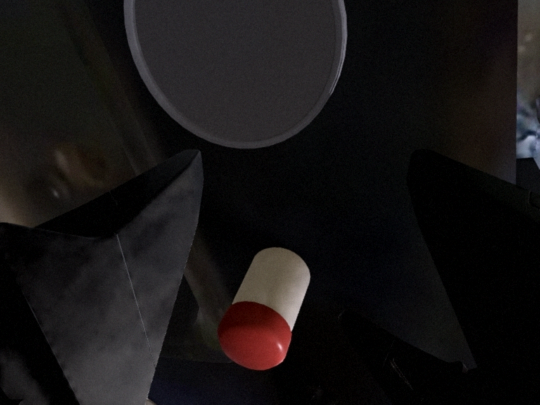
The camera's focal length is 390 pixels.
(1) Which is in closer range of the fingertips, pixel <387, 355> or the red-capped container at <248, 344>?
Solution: the red-capped container at <248, 344>
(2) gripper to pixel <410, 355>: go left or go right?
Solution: right
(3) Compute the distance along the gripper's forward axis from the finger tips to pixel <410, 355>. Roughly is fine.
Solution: 4 cm
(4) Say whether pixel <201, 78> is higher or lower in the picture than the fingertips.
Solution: higher
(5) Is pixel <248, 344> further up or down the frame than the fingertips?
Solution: down
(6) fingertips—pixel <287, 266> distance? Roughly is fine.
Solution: 14 cm
